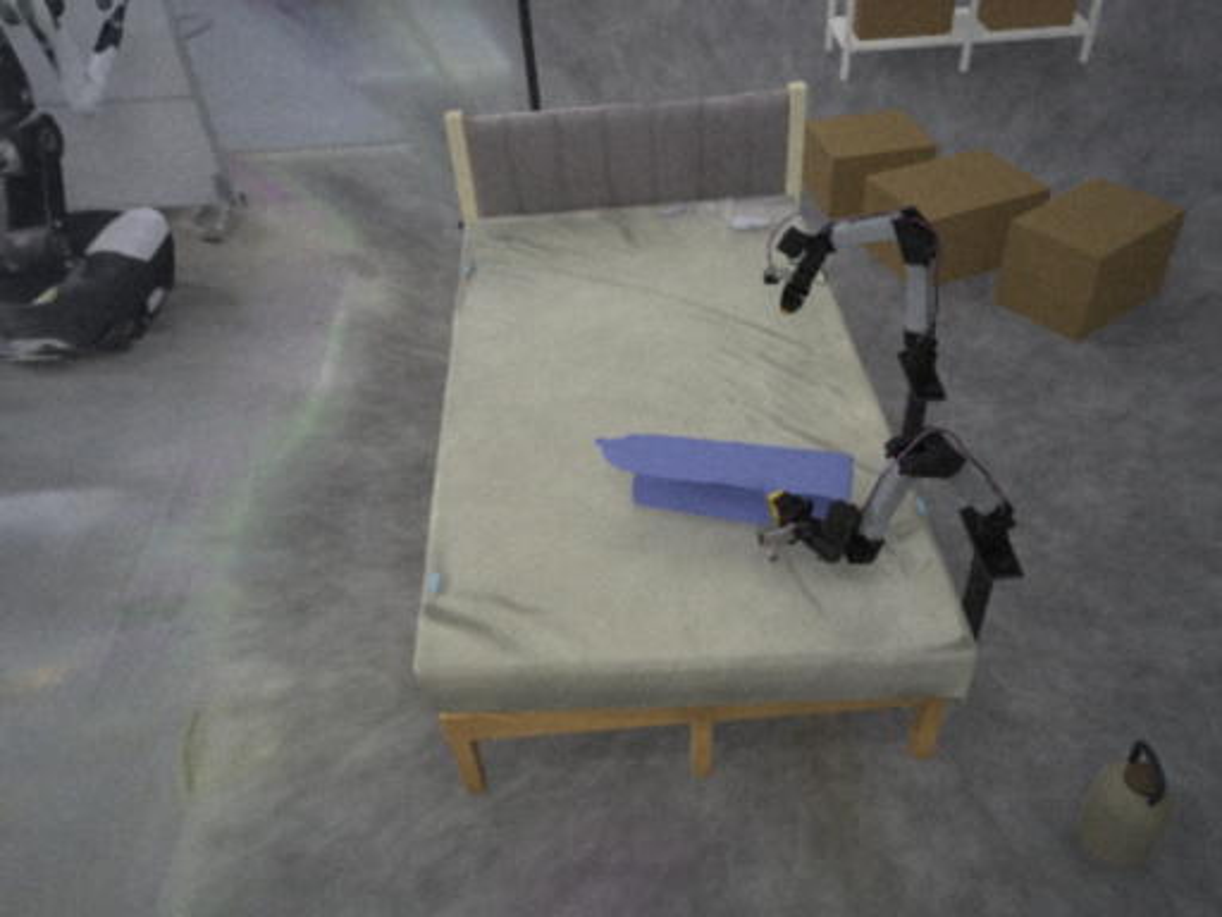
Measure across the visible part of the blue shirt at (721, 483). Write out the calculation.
Physical size ≈ 18.3 cm
Edges: (718, 517), (726, 442)
Apparent size = √((726 − 718)² + (517 − 442)²) = 75 px
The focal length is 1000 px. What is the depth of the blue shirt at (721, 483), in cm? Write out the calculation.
Depth = focal length × physical size / apparent size = 1000 × 18.3 / 75 = 244.0 cm
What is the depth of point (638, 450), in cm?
231.1
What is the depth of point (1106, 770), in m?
2.113
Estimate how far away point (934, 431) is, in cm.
197.9
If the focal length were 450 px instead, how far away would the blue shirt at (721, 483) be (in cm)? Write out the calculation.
Depth = focal length × physical size / apparent size = 450 × 18.3 / 75 = 109.8 cm
